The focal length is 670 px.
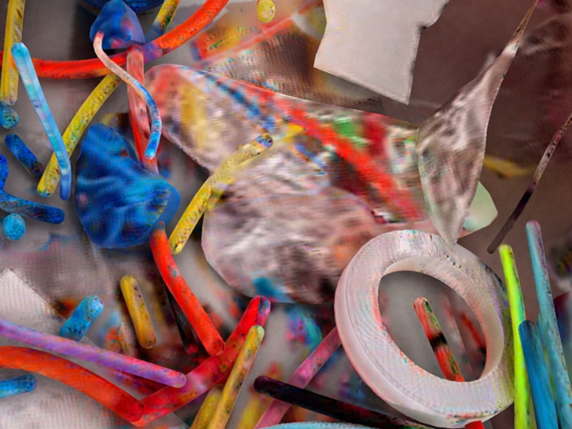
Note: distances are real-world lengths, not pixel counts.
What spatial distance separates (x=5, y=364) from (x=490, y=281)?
0.603 ft

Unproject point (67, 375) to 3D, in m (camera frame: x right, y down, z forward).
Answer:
(-0.072, 0.053, 0.219)

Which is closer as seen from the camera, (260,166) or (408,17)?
(260,166)

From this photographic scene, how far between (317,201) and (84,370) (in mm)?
108

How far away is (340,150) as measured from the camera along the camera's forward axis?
0.923 ft

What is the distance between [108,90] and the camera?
277 millimetres

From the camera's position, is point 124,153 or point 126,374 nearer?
point 126,374

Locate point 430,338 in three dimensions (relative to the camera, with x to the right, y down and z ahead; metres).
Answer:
(0.055, 0.047, 0.252)

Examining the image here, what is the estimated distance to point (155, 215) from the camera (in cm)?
24.7

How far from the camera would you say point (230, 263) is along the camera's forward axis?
25.7 centimetres

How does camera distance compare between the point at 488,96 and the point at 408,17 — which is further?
the point at 408,17

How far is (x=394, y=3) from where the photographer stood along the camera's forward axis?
1.020ft

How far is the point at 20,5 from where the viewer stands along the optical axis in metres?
0.28

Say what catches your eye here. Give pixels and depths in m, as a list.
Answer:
- bent red pipe cleaner (257, 307): 0.246 m
- bent orange pipe cleaner (55, 367): 0.219 m
- white tape roll (424, 394): 0.226 m
- curved orange pipe cleaner (189, 31): 0.282 m
- curved yellow pipe cleaner (71, 141): 0.264 m

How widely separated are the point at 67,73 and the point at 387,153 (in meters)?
0.14

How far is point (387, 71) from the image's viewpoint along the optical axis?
307 millimetres

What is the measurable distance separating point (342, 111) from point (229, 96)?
5.0 cm

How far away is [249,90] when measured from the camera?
289 mm
